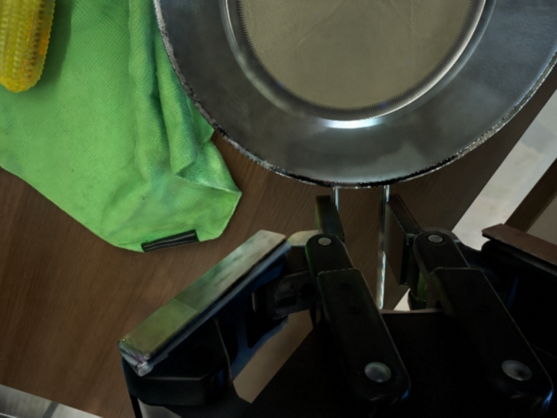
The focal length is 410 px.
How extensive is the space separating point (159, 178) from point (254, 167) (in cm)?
7.5

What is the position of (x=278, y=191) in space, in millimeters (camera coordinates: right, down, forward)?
(-1, -15, 335)

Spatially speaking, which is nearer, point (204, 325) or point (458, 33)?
point (204, 325)

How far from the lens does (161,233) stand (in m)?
0.342

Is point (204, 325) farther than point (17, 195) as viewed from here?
No

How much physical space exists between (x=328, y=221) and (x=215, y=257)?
22.8cm

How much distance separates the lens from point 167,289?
37.3 centimetres

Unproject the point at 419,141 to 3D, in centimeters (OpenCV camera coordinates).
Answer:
(5.4, -2.6, 15.8)

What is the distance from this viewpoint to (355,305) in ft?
0.308

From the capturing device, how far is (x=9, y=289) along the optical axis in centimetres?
37.2

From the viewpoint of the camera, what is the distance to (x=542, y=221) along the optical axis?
0.205m

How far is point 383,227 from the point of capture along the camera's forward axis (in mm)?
165

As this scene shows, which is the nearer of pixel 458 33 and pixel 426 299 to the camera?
pixel 426 299

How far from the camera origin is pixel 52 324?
0.389 metres

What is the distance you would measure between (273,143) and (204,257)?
0.224 m

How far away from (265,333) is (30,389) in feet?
1.392

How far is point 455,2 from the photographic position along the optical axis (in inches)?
5.90
